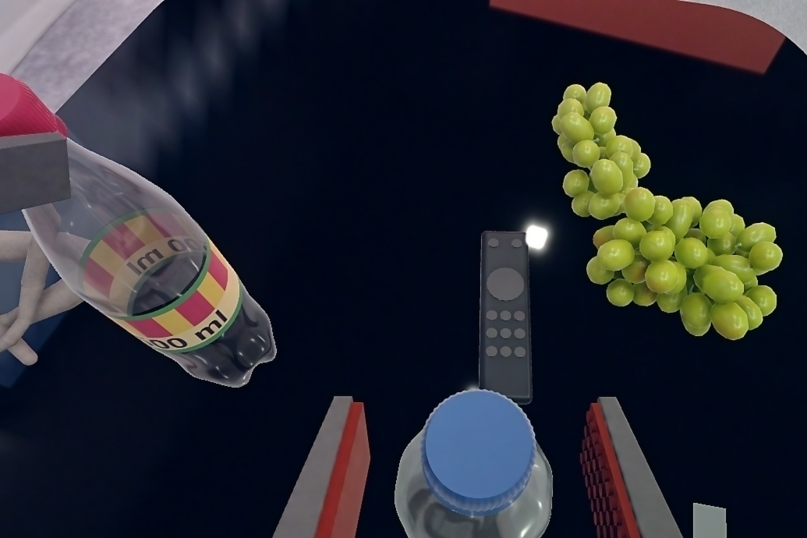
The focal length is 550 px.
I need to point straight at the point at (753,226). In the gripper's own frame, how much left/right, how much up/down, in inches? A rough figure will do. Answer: 8 in right and 2 in down
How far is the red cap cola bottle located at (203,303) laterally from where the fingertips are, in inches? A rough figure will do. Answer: 5 in left
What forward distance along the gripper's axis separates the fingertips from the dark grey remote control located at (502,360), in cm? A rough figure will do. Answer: 20 cm
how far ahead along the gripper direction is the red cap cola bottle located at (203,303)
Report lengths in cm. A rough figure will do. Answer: 13 cm
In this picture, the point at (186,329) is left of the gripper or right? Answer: left
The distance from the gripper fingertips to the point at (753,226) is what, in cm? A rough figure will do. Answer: 32 cm
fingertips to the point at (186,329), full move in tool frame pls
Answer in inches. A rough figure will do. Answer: 6 in left, 2 in down and 5 in forward
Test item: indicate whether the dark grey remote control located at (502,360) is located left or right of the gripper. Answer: right
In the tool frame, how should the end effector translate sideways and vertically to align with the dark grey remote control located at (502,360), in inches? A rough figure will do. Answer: 1 in right and 5 in down
